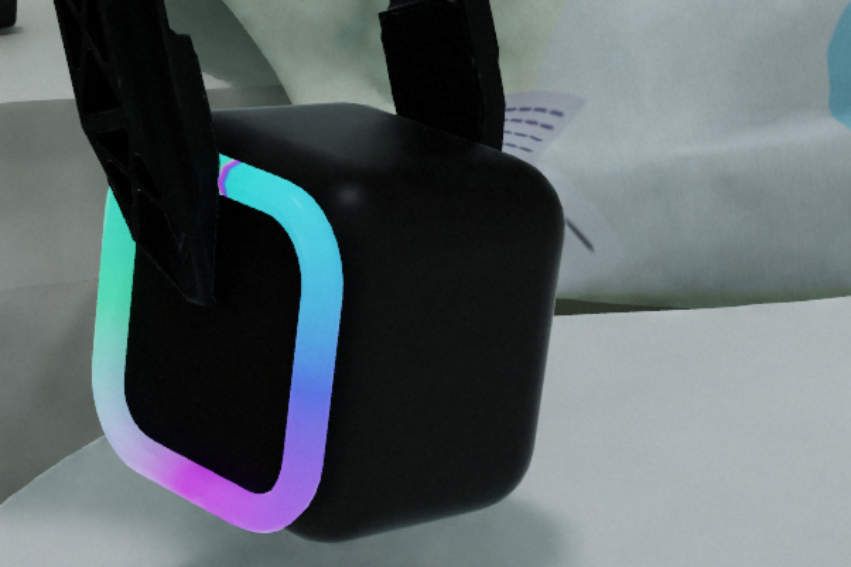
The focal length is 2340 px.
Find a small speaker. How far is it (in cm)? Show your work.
Position in the image: (300, 430)
Endpoints: (99, 289), (548, 353)
Apparent span = sqrt((548 - 99)^2 + (353 - 289)^2) = 454 px
True span ≈ 9.6 cm
Depth = focal length * true span / apparent span = 2340 * 9.6 / 454 = 49.5 cm
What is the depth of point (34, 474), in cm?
88.1
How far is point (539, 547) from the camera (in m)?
0.564
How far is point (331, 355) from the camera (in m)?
0.455
